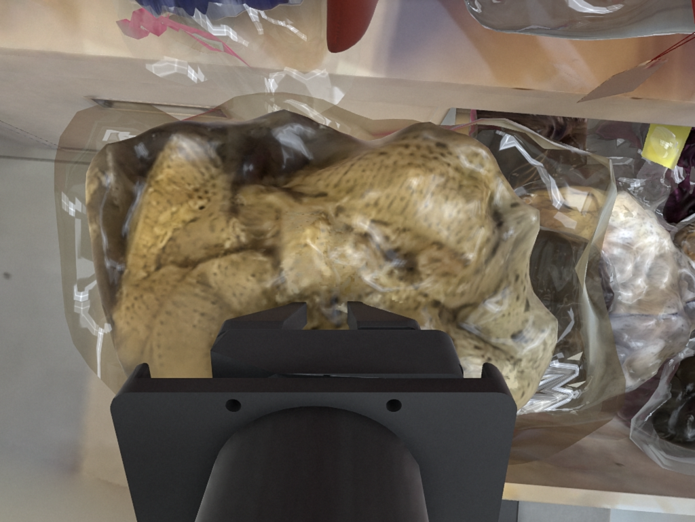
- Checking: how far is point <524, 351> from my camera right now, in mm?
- Approx. 227 millimeters
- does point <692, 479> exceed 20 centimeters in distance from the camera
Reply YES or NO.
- YES
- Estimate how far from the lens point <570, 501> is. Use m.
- Approx. 0.488 meters
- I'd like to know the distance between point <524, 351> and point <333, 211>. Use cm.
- Approx. 11.4 centimeters
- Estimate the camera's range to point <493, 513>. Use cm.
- Approx. 13.5 centimeters
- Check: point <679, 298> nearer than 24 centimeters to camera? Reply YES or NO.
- NO
